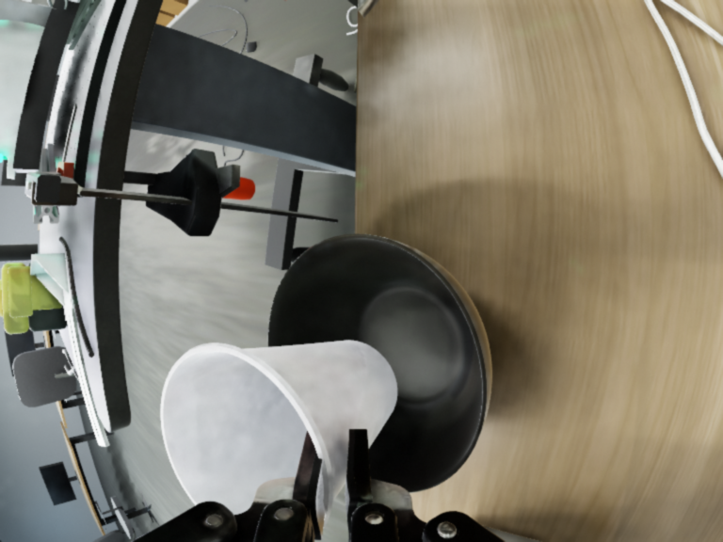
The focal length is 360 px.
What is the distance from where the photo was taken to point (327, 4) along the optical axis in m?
1.067

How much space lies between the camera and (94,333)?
0.613 feet

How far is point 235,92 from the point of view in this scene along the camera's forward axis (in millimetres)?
336

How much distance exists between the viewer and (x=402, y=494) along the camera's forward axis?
0.296 feet

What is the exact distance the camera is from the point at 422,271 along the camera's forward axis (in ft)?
0.796

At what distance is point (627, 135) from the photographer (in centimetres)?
17.0

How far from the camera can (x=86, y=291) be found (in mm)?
196

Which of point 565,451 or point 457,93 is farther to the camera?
point 457,93

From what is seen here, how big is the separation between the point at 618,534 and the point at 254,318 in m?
1.321

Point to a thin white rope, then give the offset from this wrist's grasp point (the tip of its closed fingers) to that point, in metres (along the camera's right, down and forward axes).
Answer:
[718, 164], offset (0.222, -0.130, 0.007)

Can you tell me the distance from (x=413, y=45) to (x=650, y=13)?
19.1 cm

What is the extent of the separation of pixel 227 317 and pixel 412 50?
1.404m

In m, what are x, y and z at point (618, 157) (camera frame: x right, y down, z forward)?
(0.161, -0.071, 0.175)

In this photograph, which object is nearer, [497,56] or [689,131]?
[689,131]

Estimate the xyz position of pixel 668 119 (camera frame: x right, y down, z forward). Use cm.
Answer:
(19.3, -9.5, 15.1)

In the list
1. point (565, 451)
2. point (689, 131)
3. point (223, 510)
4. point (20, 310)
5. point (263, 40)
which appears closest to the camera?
point (223, 510)

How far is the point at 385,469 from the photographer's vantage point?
0.740 feet

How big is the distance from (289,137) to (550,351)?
1.207 ft
